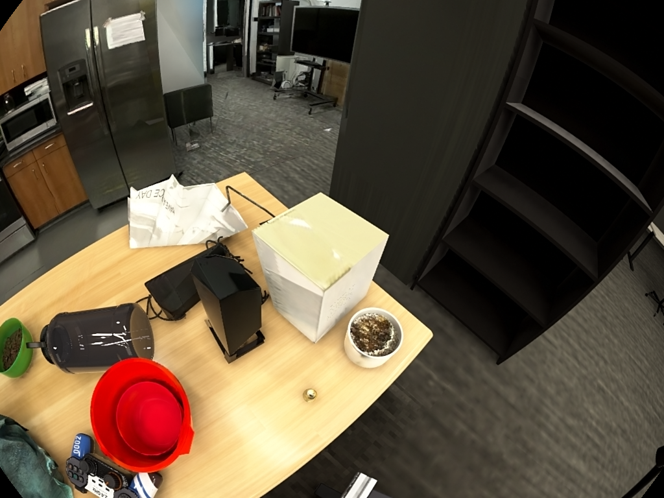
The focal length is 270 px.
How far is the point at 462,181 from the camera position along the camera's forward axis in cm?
116.4

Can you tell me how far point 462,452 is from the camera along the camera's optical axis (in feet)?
3.332

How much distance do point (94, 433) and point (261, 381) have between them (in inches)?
9.86

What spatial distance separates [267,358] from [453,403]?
1307mm

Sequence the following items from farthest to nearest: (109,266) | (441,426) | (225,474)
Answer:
(441,426) > (109,266) > (225,474)

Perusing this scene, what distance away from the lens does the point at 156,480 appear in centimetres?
20.5

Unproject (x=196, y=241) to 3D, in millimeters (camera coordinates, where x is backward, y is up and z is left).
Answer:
(-505, 15, 272)

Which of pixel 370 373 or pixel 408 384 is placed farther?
pixel 408 384

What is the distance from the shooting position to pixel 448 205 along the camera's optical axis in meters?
1.252

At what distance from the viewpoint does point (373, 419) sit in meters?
1.139

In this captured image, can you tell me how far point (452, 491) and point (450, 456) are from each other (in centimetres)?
19.9

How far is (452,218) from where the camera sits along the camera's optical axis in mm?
1262

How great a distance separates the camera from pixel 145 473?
0.204 m

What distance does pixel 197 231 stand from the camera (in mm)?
498

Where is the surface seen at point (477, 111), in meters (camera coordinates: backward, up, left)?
(-0.922, 0.570, -0.602)

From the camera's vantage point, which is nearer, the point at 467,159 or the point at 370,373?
the point at 370,373

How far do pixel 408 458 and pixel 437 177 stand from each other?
1.372 metres
